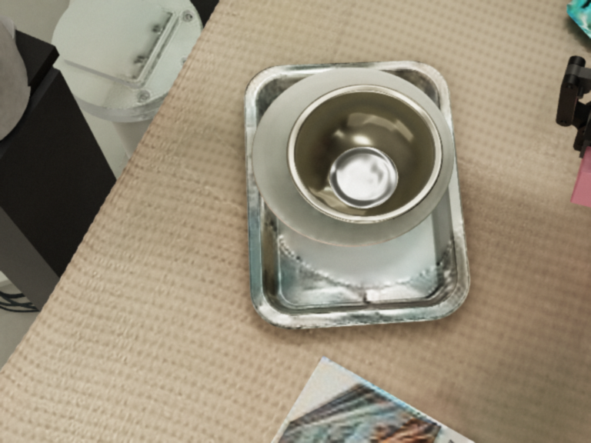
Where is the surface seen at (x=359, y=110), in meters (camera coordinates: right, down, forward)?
(0.059, -0.103, 0.893)

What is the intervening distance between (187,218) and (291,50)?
7.99 inches

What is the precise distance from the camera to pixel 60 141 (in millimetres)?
1026

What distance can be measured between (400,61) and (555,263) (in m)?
0.240

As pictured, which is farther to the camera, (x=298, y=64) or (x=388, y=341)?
(x=298, y=64)

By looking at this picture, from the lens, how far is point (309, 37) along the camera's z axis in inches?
37.94

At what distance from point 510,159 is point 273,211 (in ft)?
0.746

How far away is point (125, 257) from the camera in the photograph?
88.1 centimetres

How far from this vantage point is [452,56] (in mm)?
946

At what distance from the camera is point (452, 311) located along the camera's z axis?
825mm

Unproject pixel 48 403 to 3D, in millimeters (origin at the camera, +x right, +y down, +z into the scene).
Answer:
(-213, 156, 832)

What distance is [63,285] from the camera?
87.4cm

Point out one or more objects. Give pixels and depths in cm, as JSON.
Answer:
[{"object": "small steel bowl", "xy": [370, 136], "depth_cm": 90.3}]

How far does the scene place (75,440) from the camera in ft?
2.683

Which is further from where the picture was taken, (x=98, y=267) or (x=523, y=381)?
(x=98, y=267)

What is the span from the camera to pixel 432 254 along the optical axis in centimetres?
86.3

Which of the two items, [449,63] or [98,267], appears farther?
[449,63]

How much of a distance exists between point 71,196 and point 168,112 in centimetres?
22.4
